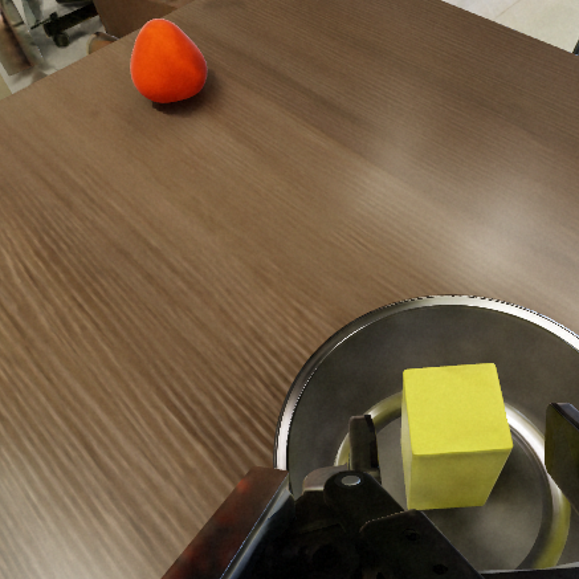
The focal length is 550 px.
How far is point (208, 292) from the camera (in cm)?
28.1
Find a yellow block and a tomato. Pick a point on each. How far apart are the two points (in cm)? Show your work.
Yellow block: at (435, 436), depth ≈ 16.4 cm
Tomato: at (163, 44), depth ≈ 33.3 cm
Gap across the image ≈ 24.7 cm
Depth gap = 33.3 - 16.4 = 16.9 cm
Distance = √(gap across the image² + depth gap²) = √(24.7² + 16.9²) = 29.9 cm
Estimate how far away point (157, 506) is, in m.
0.223
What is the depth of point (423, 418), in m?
0.167
